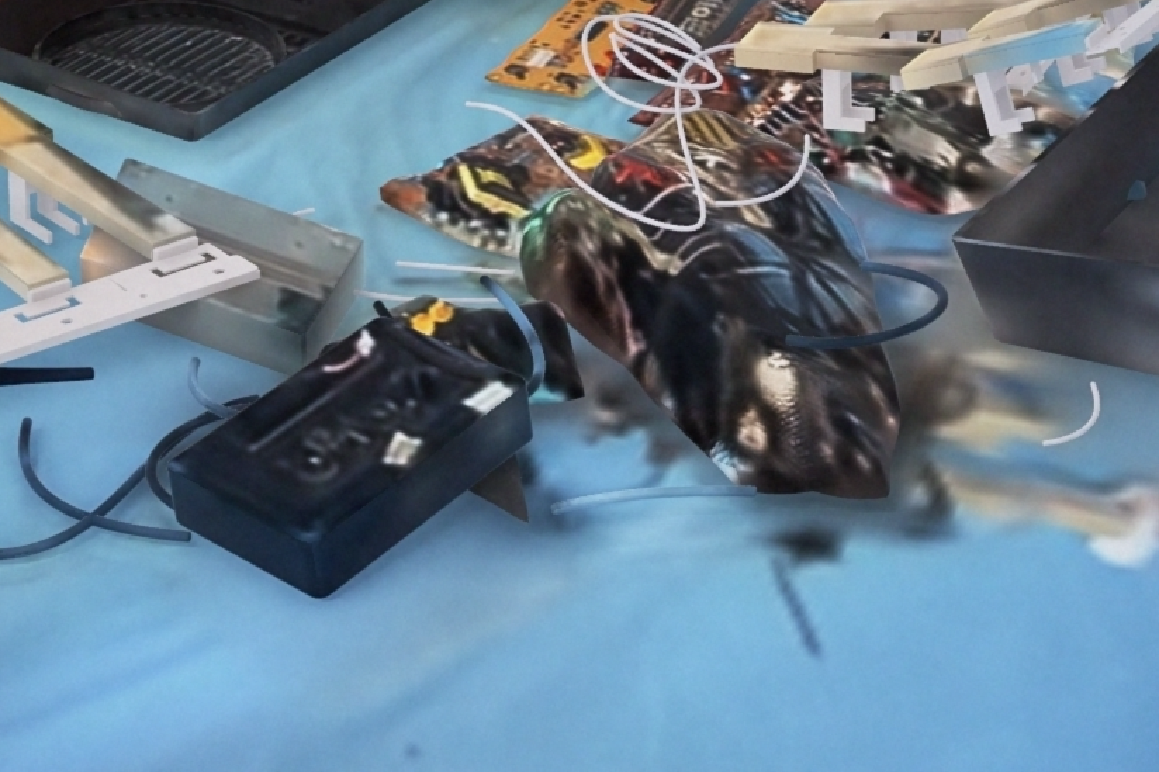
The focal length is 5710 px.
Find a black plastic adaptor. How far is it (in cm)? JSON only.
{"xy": [357, 471], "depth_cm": 197.9}
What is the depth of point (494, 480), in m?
2.016
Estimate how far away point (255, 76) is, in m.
2.346
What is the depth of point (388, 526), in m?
1.976
